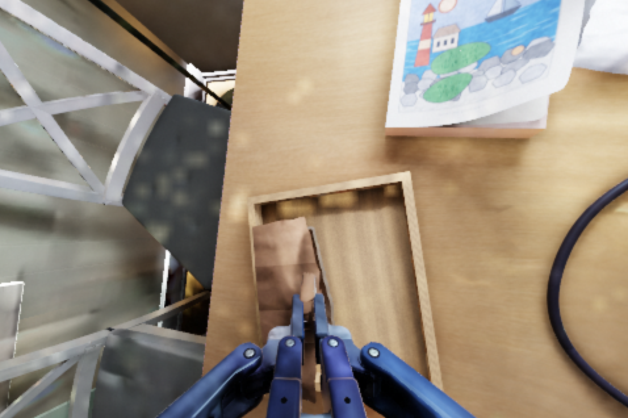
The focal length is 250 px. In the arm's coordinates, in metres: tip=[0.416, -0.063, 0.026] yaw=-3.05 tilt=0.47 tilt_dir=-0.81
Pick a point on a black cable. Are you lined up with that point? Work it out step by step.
Black cable: pixel (561, 251)
Going straight down, the gripper lands at: (332, 278)
Offset right in the picture ~ 0.192 m
Offset up in the picture ~ 0.034 m
Picture right, in the arm's axes = (cos(yaw), sin(yaw)) = (cos(-3.05), sin(-3.05)) = (-0.996, -0.091)
Picture up, in the arm's axes = (-sin(yaw), cos(yaw)) = (0.091, -0.996)
Move = offset right * picture right + offset up * picture up = 0.192 * (-0.996, -0.091) + 0.034 * (0.091, -0.996) = (-0.188, -0.051) m
Goal = tip + move = (0.416, -0.063) + (-0.188, -0.051) = (0.228, -0.114) m
Distance to move = sqrt((-0.188)**2 + (-0.051)**2) = 0.195 m
Lined up (within 0.02 m)? 0.195 >= 0.02, so no
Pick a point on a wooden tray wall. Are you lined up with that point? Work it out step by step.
Wooden tray wall: pixel (344, 185)
Going straight down, the gripper lands at: (332, 278)
Offset right in the picture ~ 0.016 m
Offset up in the picture ~ 0.095 m
Picture right, in the arm's axes = (cos(yaw), sin(yaw)) = (cos(-3.05), sin(-3.05)) = (-0.996, -0.091)
Picture up, in the arm's axes = (-sin(yaw), cos(yaw)) = (0.091, -0.996)
Move = offset right * picture right + offset up * picture up = 0.016 * (-0.996, -0.091) + 0.095 * (0.091, -0.996) = (-0.007, -0.096) m
Goal = tip + move = (0.416, -0.063) + (-0.007, -0.096) = (0.409, -0.159) m
Distance to move = sqrt((-0.007)**2 + (-0.096)**2) = 0.096 m
Lined up (within 0.02 m)? 0.096 >= 0.02, so no
